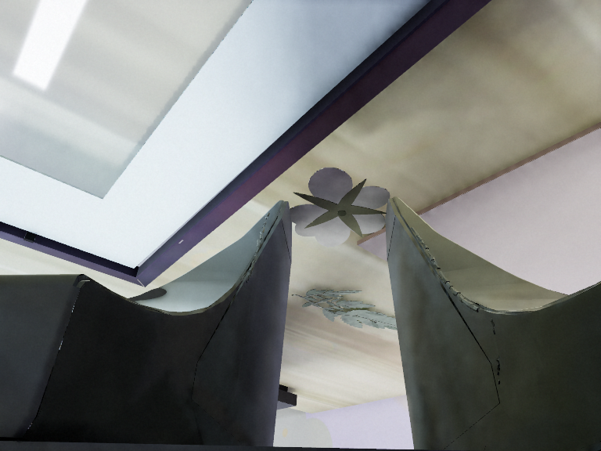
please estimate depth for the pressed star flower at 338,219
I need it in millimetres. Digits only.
151

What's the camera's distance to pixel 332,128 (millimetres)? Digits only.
152

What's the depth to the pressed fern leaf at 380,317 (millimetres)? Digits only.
324

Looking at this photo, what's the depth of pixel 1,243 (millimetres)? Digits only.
283

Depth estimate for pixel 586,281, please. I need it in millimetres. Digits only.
262

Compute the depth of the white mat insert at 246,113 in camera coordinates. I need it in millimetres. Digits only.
156

